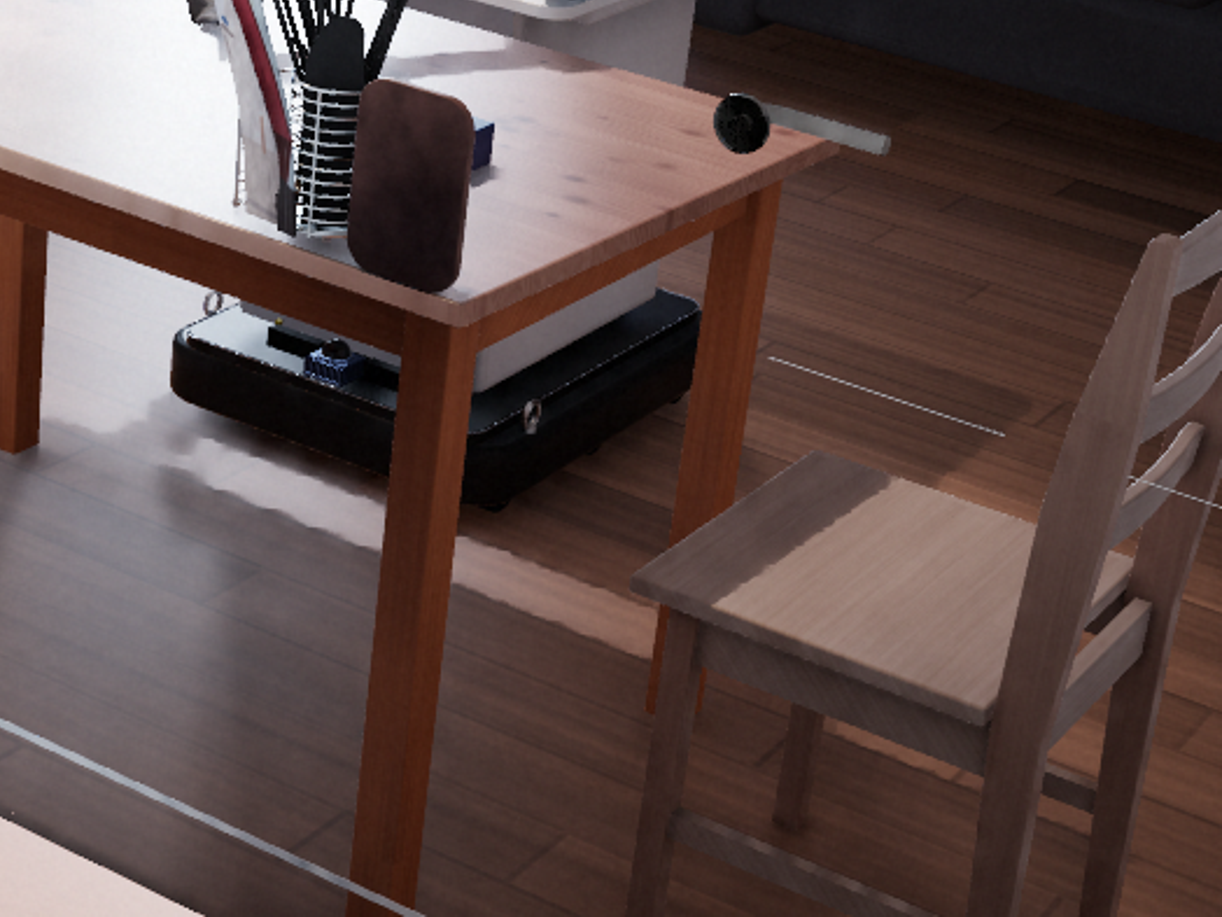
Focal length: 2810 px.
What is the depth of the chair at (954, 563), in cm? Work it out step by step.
Real size ≈ 54.7 cm
Endpoints: (648, 563), (1191, 563)
Size in the image = 1191 - 648 = 543 px
Depth = focal length · real size / size in the image = 2810 · 54.7 / 543 = 283.1 cm
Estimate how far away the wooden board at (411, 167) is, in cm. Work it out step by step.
Real size ≈ 18.5 cm
Endpoints: (399, 282), (420, 86)
Size in the image = √((420 - 399)² + (282 - 86)²) = 197 px
Depth = focal length · real size / size in the image = 2810 · 18.5 / 197 = 263.9 cm
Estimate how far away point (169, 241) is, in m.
2.74
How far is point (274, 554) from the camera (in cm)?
363.6
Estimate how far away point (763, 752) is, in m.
3.30
